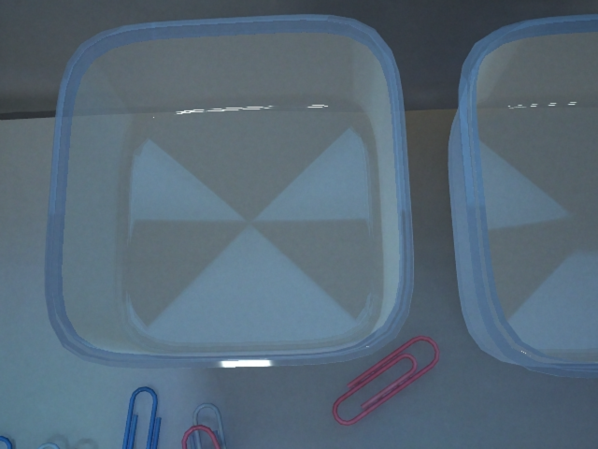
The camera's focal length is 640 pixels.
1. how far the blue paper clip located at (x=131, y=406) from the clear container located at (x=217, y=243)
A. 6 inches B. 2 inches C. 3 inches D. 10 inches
B
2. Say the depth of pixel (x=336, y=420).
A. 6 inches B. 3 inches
A
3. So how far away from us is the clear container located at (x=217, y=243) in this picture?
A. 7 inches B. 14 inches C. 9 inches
A
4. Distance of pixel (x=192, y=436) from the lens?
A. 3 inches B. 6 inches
B
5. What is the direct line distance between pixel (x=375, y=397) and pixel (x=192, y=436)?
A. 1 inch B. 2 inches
B
